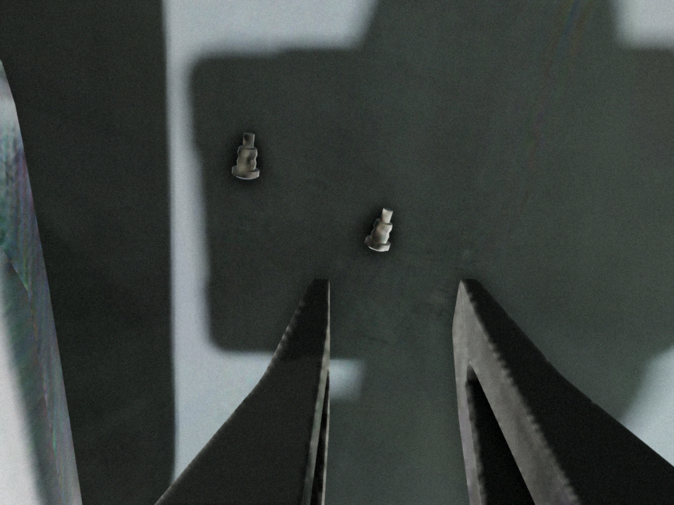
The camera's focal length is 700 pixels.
depth of the small grey stepped cylinder near (377, 234)
I need it in cm. A rough figure will do.
14 cm
Estimate the camera's range to the surface at (453, 228). I need it in cm. A rough figure will do.
14 cm
Quick one: depth of the surface at (38, 456)? I need it in cm. A rough figure will do.
9 cm
Give me the range from the camera to the surface at (303, 338). I need it in cm. A rough figure will do.
10 cm
Can you tell me whether the surface at (133, 71) or the surface at (242, 440) is closer to the camera?
the surface at (242, 440)
Okay, the surface at (88, 487) versus the surface at (226, 198): which one's closer to the camera?
the surface at (226, 198)
So how far is the small grey stepped cylinder near (377, 234) from the surface at (242, 440)? I need it in cm. A rough figure will do.
7 cm
